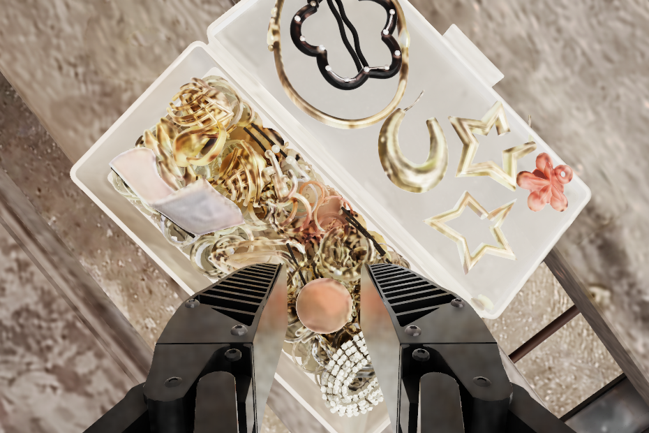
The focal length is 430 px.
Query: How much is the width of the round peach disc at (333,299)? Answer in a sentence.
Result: My estimate is 2.3 centimetres.
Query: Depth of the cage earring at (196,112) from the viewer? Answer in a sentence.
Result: The depth is 16.4 centimetres.
